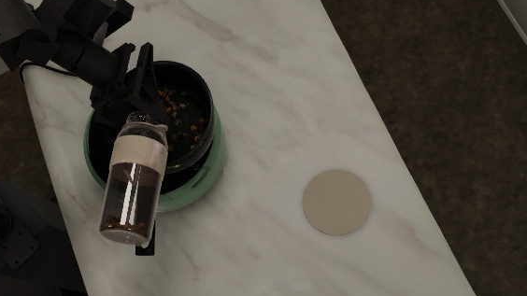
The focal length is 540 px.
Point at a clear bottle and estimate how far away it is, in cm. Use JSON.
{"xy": [130, 165], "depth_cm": 78.4}
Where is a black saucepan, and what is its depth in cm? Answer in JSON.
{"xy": [166, 73], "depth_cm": 96.8}
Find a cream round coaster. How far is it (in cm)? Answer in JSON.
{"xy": [342, 211], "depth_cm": 100.3}
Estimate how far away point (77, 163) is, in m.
1.092
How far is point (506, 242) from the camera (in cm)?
165.5
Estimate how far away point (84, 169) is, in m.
1.087
